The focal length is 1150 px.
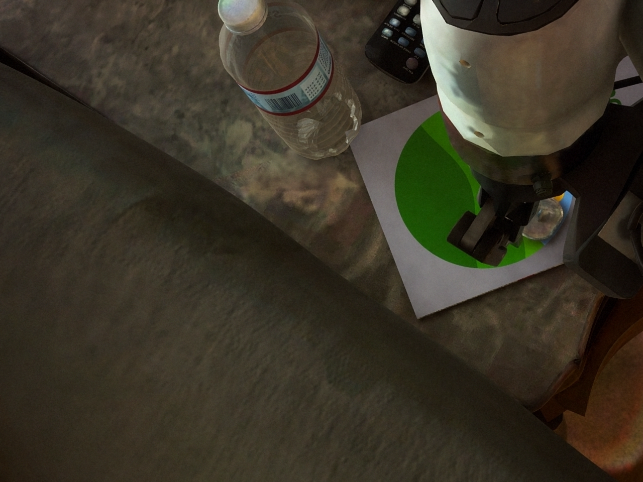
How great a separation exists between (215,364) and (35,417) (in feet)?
0.384

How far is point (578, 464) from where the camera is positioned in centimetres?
68.3

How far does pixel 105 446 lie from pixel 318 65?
27.3 cm

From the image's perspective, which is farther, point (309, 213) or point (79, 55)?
point (79, 55)

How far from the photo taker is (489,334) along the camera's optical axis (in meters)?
0.805

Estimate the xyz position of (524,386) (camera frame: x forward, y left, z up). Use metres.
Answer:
(0.792, -0.139, -0.100)

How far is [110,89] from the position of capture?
910 millimetres

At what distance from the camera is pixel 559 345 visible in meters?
0.794

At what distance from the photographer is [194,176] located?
794mm

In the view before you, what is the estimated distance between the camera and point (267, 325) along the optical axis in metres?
0.697

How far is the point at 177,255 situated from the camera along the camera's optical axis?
2.357ft

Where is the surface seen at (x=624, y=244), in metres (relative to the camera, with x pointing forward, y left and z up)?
(0.592, -0.156, -0.002)

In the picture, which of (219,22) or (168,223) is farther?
(219,22)

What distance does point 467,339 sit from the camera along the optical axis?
2.647 ft

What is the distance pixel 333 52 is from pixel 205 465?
357mm

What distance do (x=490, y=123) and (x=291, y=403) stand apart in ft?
0.747

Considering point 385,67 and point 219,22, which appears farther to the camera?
point 219,22

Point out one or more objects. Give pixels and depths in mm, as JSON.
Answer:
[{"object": "clear plastic water bottle", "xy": [327, 117], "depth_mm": 793}]
